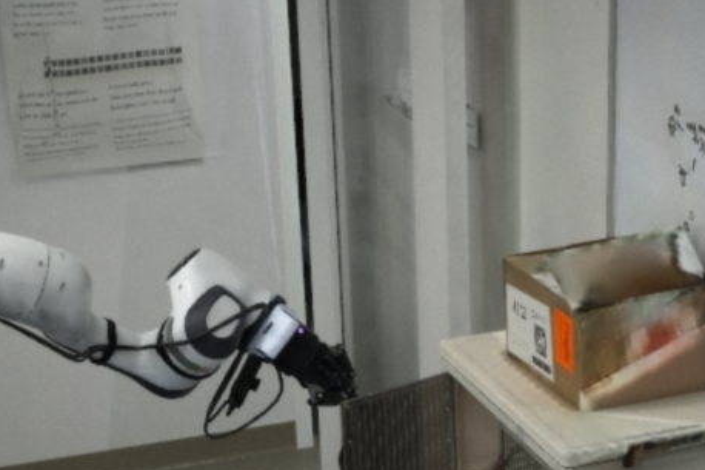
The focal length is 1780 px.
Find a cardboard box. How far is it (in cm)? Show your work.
Location: (647, 287)
Edges: (595, 240), (626, 405)
Size in the image = √((626 − 595)² + (405 − 240)²) = 168 px
Actual size ≈ 23.2 cm
Distance from the camera = focal length × actual size ÷ size in the image = 1780 × 23.2 ÷ 168 = 245.8 cm
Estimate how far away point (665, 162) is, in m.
2.610
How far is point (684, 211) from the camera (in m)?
2.575
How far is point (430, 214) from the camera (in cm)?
321.7
